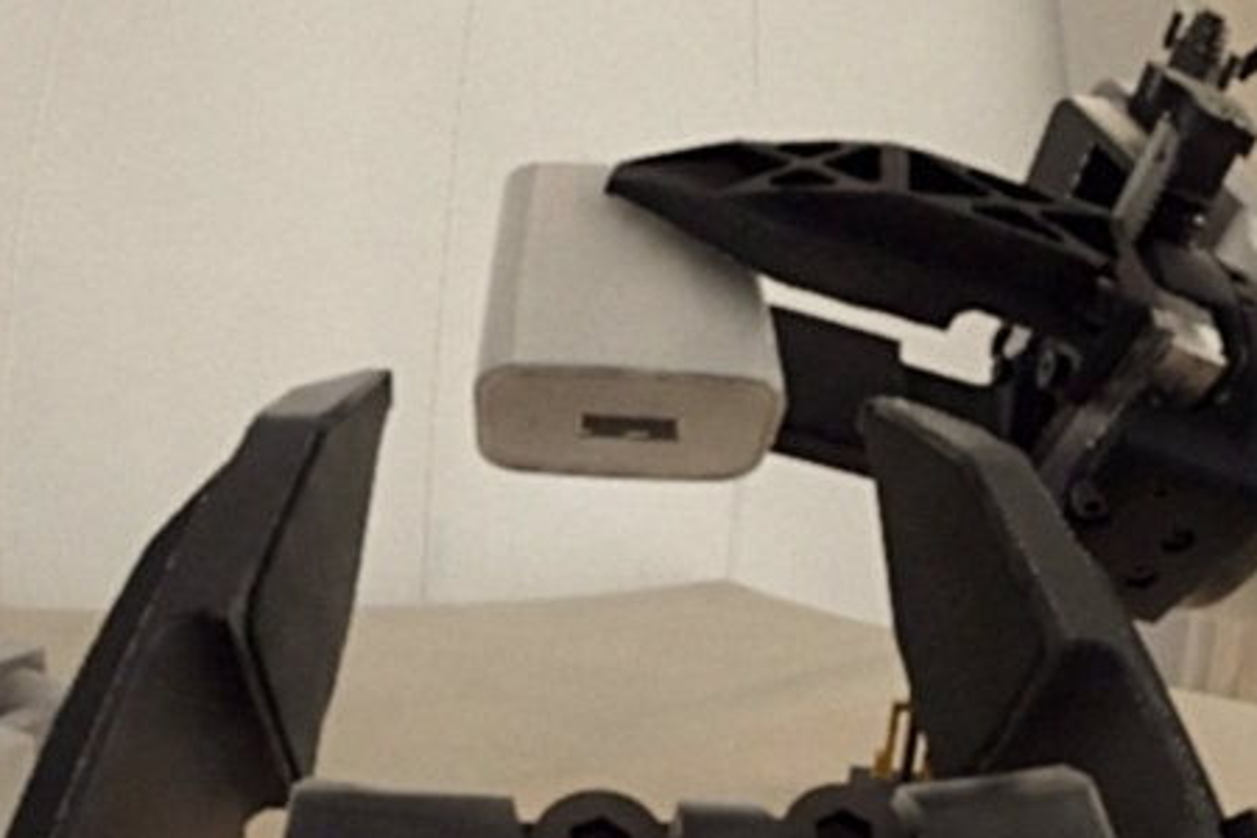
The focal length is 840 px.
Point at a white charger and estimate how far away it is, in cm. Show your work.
Position in the image: (624, 328)
Opposite edges: (483, 311), (770, 331)
Size in pixels = √((770 - 483)² + (331 - 311)²) = 288 px
Physical size ≈ 3.7 cm
Distance from the camera = focal length · physical size / size in pixels = 840 · 3.7 / 288 = 10.8 cm
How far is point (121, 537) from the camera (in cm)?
67.9
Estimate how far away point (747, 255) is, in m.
0.110
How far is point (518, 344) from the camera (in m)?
0.102
